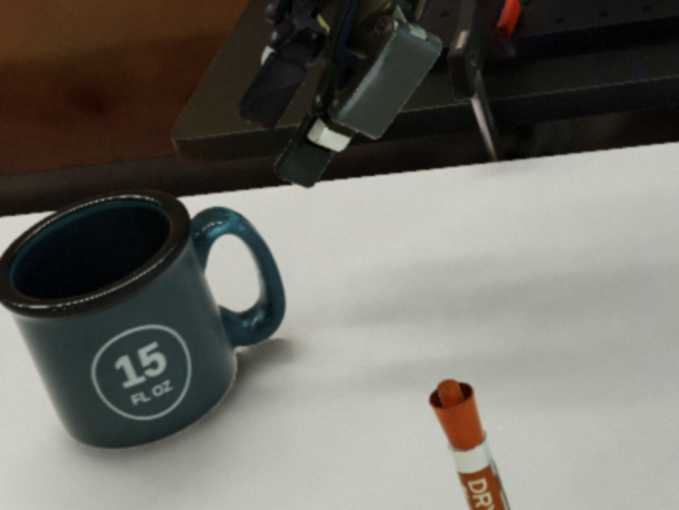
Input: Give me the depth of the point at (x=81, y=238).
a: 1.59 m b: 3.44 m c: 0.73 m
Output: a
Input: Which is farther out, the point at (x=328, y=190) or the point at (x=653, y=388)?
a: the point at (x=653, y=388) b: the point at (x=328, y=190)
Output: b
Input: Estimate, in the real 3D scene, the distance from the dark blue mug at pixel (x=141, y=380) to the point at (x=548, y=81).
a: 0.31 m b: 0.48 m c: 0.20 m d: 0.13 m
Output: a
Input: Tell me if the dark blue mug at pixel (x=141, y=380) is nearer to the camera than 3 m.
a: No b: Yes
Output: b
